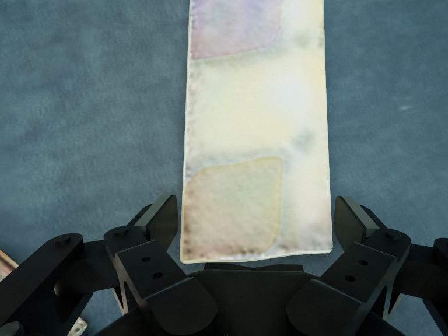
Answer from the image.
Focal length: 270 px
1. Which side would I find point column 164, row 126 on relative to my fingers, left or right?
Left, no doubt.
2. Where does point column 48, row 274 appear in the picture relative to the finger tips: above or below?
In the picture, point column 48, row 274 is below the finger tips.
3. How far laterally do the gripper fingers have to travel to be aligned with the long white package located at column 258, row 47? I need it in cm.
Around 0.1cm right.
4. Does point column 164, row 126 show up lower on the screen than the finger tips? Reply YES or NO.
NO.
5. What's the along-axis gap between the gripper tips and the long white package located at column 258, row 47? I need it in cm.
Estimated 3.6cm.
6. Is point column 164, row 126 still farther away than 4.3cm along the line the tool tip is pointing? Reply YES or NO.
YES
